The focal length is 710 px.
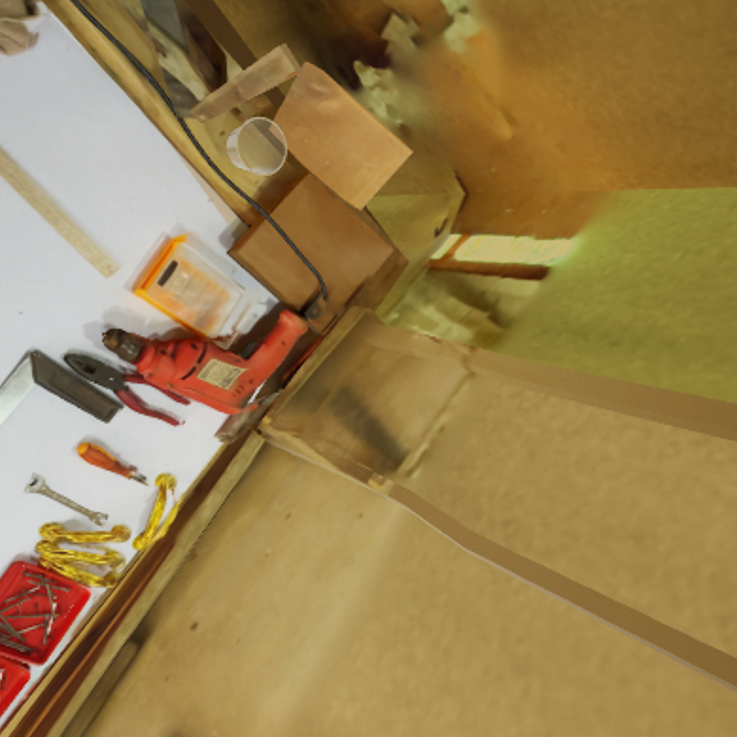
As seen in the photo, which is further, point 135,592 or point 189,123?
point 135,592

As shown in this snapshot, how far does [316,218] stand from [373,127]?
196mm

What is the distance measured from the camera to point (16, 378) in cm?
92.5

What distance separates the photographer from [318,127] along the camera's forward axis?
987 millimetres

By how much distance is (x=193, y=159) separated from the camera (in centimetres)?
99.2

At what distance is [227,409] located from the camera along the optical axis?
1.057 metres

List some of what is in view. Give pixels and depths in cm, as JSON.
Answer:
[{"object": "thin wooden strip", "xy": [16, 180], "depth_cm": 88.4}, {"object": "brown rectangular block", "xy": [314, 235], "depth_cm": 109.9}]

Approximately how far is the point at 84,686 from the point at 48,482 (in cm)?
29.9

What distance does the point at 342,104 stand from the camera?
932 mm

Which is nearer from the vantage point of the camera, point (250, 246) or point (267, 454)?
point (250, 246)

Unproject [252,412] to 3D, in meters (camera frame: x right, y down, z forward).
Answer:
(-0.180, 0.068, 1.120)

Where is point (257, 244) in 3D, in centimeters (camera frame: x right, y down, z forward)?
(-16.1, -18.1, 104.5)

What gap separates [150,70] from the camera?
93.8 centimetres

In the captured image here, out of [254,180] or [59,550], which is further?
[254,180]

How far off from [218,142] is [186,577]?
0.627m

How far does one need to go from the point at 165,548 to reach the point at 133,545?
1.78 inches

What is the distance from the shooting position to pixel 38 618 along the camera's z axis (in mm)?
988

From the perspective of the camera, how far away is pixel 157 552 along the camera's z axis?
3.489ft
